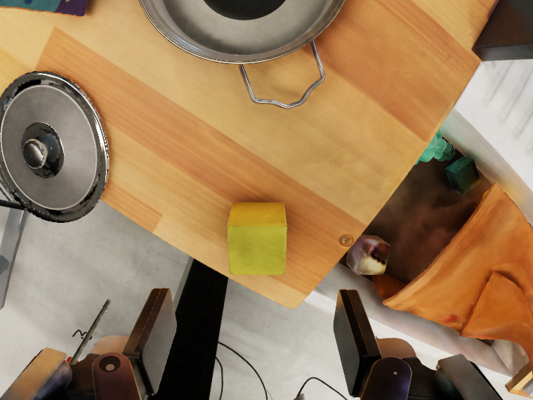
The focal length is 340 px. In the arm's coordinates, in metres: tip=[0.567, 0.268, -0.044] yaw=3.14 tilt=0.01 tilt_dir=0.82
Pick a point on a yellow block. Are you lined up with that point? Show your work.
Yellow block: pixel (266, 243)
Spot straight below the gripper: (256, 256)
Gap right in the image: about 0.005 m
Gap up in the image: about 0.008 m
Image right, in the arm's axes = (cos(yaw), sin(yaw)) = (cos(3.14), sin(3.14)) = (-1.000, 0.002)
Image up, in the arm's axes = (-sin(yaw), cos(yaw)) = (-0.002, -1.000)
Move = gap right * image right + gap up * image up = 0.005 * (-1.000, 0.002) + 0.008 * (-0.002, -1.000) = (-0.005, -0.008) m
Target = tip + move = (0.567, 0.268) + (-0.005, -0.008) = (0.562, 0.260) m
Distance to move = sqrt((-0.005)^2 + (-0.008)^2) = 0.009 m
Lined up (within 0.02 m)? 0.009 < 0.02, so yes
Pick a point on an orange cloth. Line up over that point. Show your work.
Orange cloth: pixel (472, 293)
Spot straight below the gripper: (256, 256)
Gap right in the image: about 0.186 m
Gap up in the image: about -0.086 m
Image right, in the arm's axes = (cos(yaw), sin(yaw)) = (cos(3.14), sin(3.14)) = (-1.000, 0.002)
Image up, in the arm's axes = (-sin(yaw), cos(yaw)) = (-0.002, -1.000)
Move = gap right * image right + gap up * image up = 0.186 * (-1.000, 0.002) + (-0.086) * (-0.002, -1.000) = (-0.186, 0.086) m
Target = tip + move = (0.567, 0.268) + (-0.186, 0.086) = (0.381, 0.354) m
Distance to move = sqrt((-0.186)^2 + 0.086^2) = 0.205 m
Already lined up (within 0.02 m)? 0.205 >= 0.02, so no
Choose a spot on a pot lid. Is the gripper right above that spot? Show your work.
Pot lid: pixel (48, 132)
Spot straight below the gripper: (256, 256)
Gap right in the image: about -0.126 m
Gap up in the image: about 0.061 m
Image right, in the arm's axes = (cos(yaw), sin(yaw)) = (cos(3.14), sin(3.14)) = (-1.000, 0.002)
Image up, in the arm's axes = (-sin(yaw), cos(yaw)) = (-0.002, -1.000)
Move = gap right * image right + gap up * image up = -0.126 * (-1.000, 0.002) + 0.061 * (-0.002, -1.000) = (0.126, -0.061) m
Target = tip + move = (0.567, 0.268) + (0.126, -0.061) = (0.693, 0.207) m
Distance to move = sqrt(0.126^2 + (-0.061)^2) = 0.140 m
Lined up (within 0.02 m)? 0.140 >= 0.02, so no
